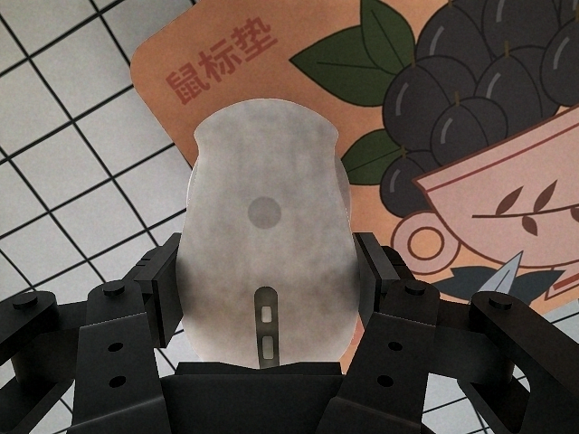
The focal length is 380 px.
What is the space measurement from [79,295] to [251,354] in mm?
190

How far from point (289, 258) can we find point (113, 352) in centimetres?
5.2

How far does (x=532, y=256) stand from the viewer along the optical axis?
0.184 m

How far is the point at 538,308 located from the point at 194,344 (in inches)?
6.77

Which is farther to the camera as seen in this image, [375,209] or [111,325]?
[375,209]

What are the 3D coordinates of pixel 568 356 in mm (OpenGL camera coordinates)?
(53, -26, -72)

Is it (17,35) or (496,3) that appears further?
(17,35)

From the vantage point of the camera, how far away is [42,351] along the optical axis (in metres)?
0.088

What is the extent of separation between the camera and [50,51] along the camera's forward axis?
0.208 m

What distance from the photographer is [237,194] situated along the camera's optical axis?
0.102 meters

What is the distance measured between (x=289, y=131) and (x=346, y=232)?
0.110 feet

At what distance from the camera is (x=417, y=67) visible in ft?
0.504

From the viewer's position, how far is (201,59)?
15.2cm

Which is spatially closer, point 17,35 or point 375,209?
point 375,209

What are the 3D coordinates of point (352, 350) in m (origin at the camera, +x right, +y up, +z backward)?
(0.034, -0.071, -0.203)

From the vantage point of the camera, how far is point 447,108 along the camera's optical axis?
0.159 m

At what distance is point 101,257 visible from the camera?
0.823 feet
